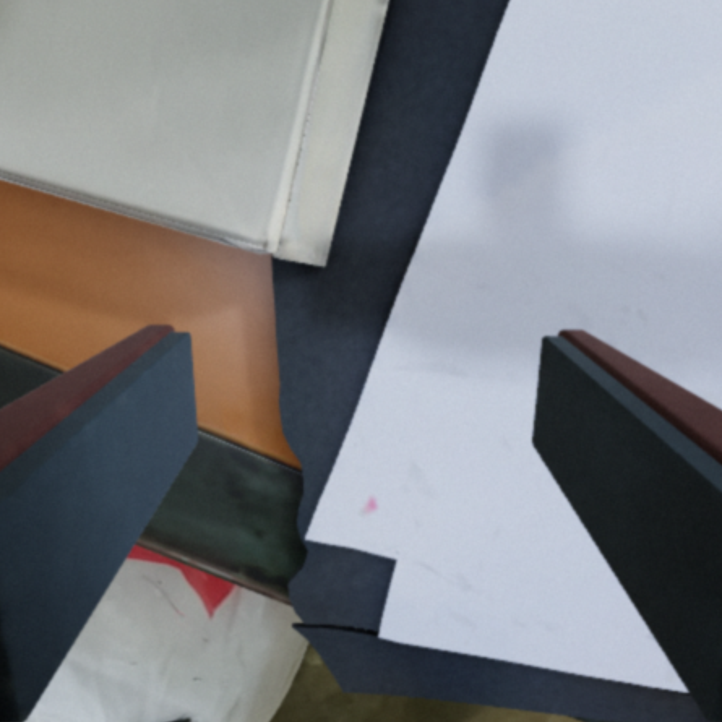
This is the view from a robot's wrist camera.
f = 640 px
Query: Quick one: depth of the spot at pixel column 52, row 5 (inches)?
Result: Approximately 8.3 inches.
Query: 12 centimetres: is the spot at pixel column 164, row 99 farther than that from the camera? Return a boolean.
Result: True
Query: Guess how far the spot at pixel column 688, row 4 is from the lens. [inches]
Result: Approximately 8.9 inches.
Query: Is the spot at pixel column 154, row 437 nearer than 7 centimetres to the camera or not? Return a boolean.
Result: False
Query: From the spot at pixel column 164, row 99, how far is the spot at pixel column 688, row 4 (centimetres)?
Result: Approximately 18.7 centimetres.
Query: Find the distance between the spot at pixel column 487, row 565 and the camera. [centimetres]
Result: Approximately 28.0 centimetres.
